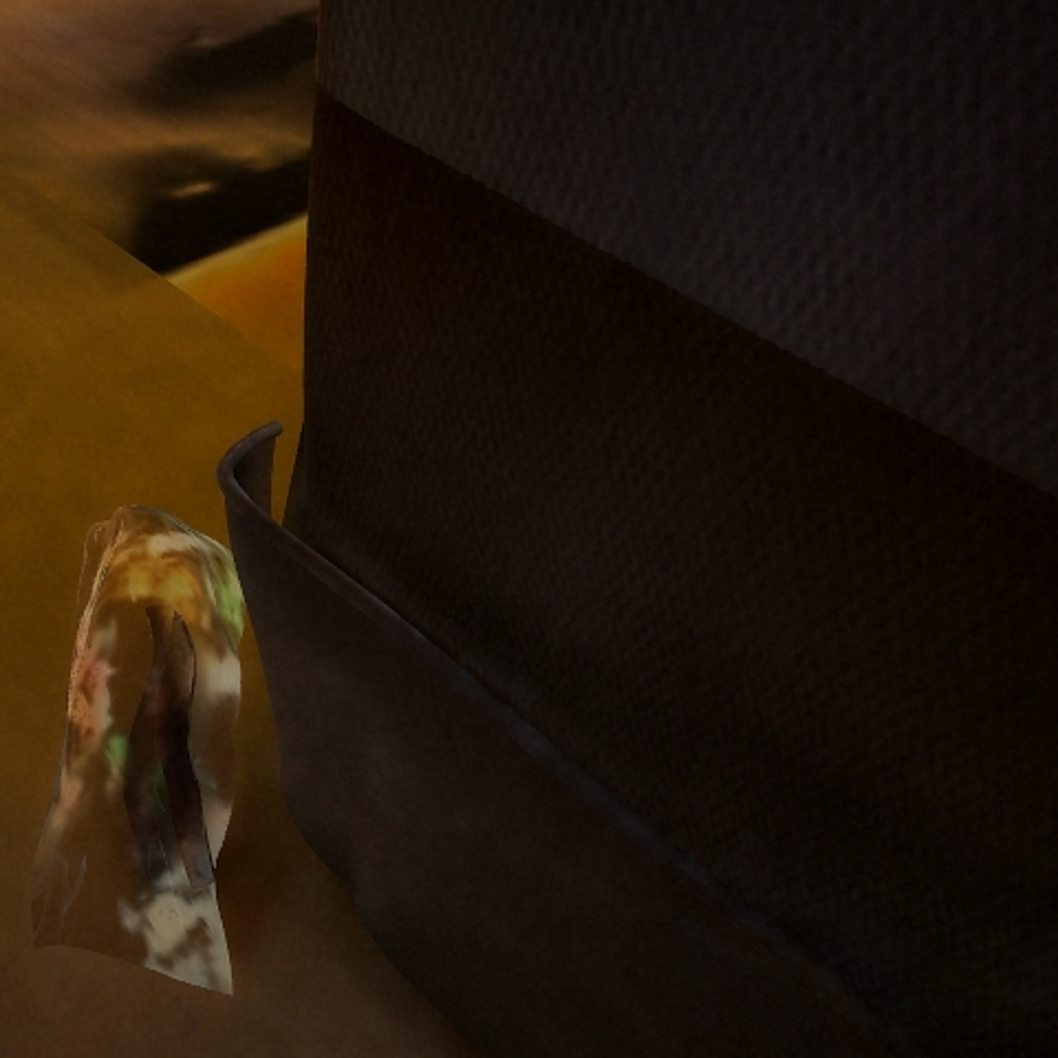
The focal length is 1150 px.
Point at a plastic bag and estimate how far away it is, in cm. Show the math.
Location: (150, 710)
Edges: (63, 746), (233, 752)
Size in pixels = √((233 − 63)² + (752 − 746)²) = 170 px
True size ≈ 7.1 cm
Depth = focal length × true size / size in pixels = 1150 × 7.1 / 170 = 48.0 cm
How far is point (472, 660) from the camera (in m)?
0.280
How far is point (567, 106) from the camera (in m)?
0.171
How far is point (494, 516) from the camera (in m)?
0.239
